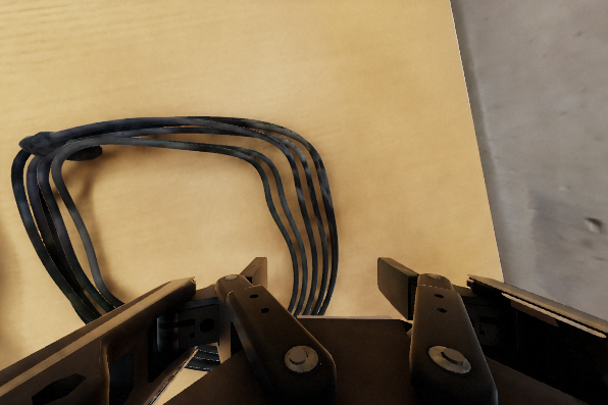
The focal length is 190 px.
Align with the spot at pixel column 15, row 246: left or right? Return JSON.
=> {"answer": "left"}
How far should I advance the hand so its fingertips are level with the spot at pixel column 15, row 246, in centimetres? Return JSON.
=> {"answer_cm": 1.3}
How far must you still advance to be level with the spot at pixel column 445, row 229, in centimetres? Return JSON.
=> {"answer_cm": 5.0}
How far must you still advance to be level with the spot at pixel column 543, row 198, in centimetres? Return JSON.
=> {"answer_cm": 1.6}
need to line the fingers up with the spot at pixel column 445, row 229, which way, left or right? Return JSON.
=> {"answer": "right"}
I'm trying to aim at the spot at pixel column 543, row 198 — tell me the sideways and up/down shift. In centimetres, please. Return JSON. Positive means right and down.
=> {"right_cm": 17.4, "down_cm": -5.0}
